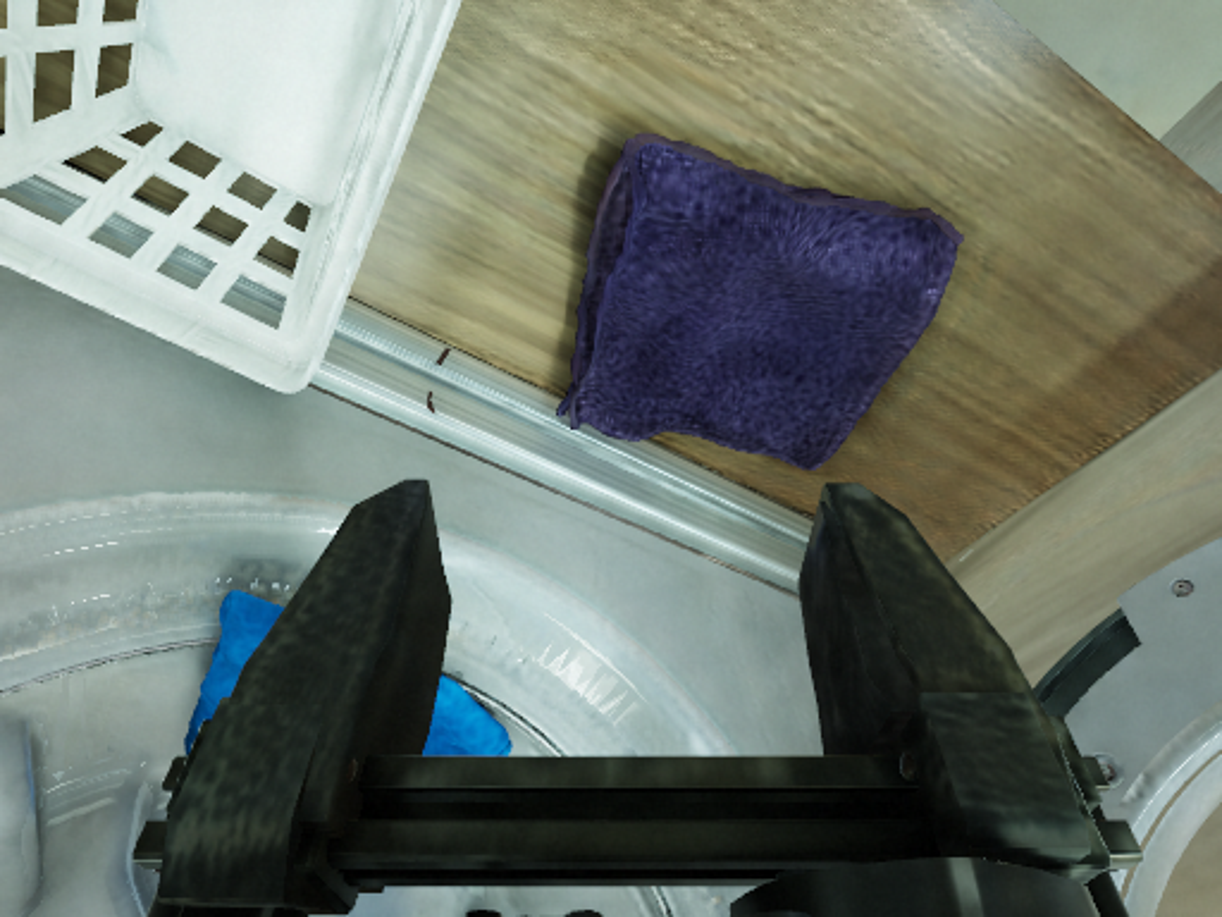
How wide do my fingers need to spread to hold the purple cloth at (724, 340)? A rough figure will do.
11 cm
Could you tell me how far apart the white plastic basket at (318, 127) and the purple cloth at (724, 340) really are? A rough figure will do.
14 cm
